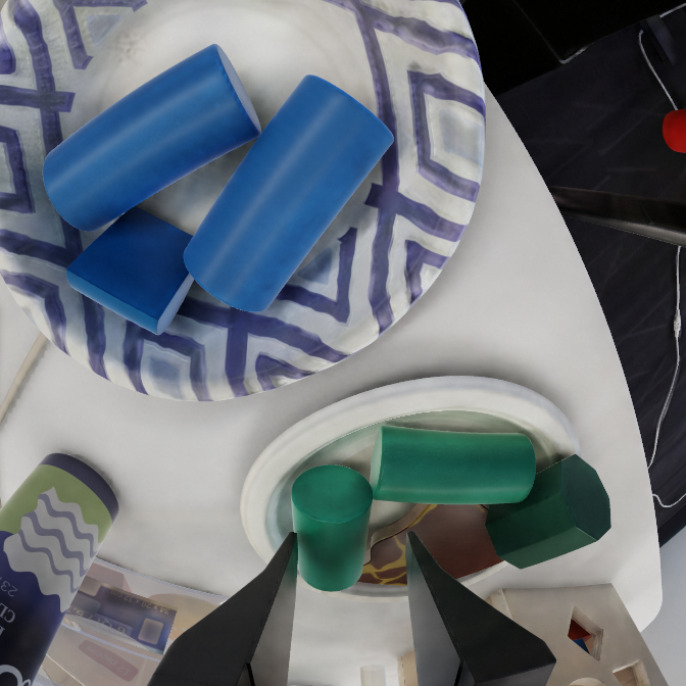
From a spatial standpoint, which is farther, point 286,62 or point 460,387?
point 460,387

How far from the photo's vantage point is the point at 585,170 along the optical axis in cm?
78.6

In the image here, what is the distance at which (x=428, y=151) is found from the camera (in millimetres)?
86

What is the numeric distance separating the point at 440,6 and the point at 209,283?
8.7 cm

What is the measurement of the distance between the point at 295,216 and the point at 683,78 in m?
1.391

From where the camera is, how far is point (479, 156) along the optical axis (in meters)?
0.079

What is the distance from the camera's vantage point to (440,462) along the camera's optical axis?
131mm

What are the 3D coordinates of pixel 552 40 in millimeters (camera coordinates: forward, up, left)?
(166, 184, -136)

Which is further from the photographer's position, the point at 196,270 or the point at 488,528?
the point at 488,528

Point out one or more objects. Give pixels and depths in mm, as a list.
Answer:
- green block (340, 521): 127 mm
- spray bottle (39, 553): 112 mm
- blue block (150, 296): 93 mm
- blue cylinder (239, 272): 92 mm

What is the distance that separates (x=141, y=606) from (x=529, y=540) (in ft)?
0.715

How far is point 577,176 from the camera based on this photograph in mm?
792

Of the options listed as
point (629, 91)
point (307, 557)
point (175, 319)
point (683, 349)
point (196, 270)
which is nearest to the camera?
point (196, 270)

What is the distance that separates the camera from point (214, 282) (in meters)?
0.093

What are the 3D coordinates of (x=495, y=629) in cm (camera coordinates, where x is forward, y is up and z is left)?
(7.8, -7.7, -3.8)

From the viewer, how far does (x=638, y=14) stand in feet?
0.314

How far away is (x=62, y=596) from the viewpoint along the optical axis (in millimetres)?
112

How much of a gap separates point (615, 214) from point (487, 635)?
13.8 centimetres
